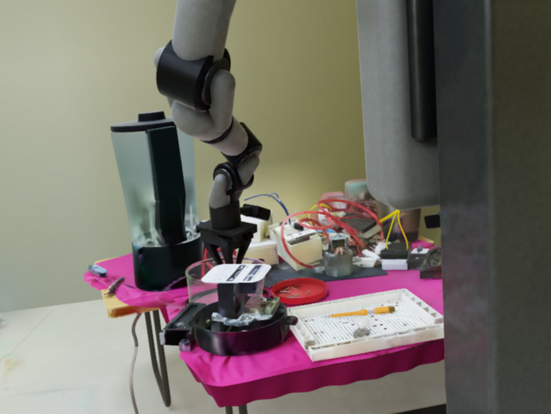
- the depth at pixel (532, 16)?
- 50.7 cm
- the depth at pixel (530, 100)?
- 52.2 cm
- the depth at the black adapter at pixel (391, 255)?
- 131.4 cm
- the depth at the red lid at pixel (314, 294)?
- 118.8 cm
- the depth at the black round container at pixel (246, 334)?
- 95.6 cm
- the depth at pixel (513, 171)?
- 53.2 cm
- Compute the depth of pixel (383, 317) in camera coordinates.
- 105.5 cm
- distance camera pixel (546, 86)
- 52.2 cm
